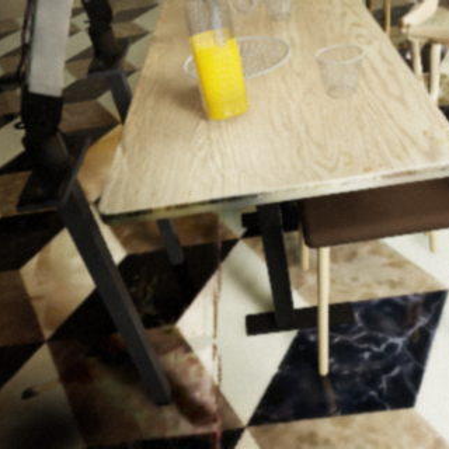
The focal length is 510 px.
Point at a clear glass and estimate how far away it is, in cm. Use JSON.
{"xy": [336, 75], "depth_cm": 93.1}
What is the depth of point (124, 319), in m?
1.138
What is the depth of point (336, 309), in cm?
149.7
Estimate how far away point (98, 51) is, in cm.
128.8
